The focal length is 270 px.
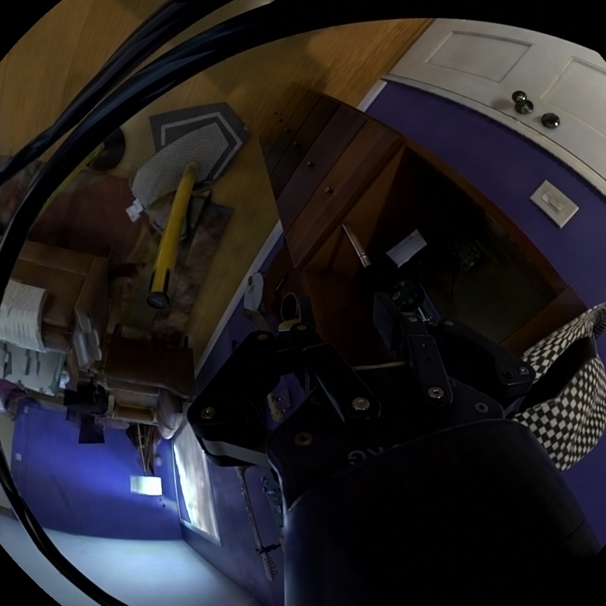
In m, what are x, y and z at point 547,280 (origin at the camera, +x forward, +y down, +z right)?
(0.188, -0.023, 0.246)

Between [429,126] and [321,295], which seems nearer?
[321,295]

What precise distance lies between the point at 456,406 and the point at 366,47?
1.629 meters

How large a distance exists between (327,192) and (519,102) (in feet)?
2.308

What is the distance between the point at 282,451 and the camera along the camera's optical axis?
0.067 meters

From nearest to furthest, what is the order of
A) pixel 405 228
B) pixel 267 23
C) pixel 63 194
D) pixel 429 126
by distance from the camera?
pixel 267 23 < pixel 405 228 < pixel 429 126 < pixel 63 194

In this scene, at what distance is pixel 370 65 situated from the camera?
3.276 feet

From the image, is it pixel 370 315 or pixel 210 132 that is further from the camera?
pixel 210 132

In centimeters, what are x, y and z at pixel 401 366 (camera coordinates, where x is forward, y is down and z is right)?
(9.9, 2.5, 3.9)

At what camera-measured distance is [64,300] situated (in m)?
1.077

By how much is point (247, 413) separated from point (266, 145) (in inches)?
47.08

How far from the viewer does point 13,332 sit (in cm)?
83.5

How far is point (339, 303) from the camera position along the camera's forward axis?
23.00 inches

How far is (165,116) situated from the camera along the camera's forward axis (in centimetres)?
100.6

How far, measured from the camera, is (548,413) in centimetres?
13.4

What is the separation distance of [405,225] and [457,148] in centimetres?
49.1

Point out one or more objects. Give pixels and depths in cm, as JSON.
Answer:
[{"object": "folded white paper", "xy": [403, 254], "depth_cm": 60.6}, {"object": "light switch", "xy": [541, 202], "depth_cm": 45.2}, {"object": "cabinet top drawer", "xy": [325, 201], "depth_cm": 53.2}, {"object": "big guitar", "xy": [241, 480], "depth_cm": 118.1}, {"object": "yellow cylinder", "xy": [157, 283], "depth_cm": 67.9}]

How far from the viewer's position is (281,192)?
0.741 meters
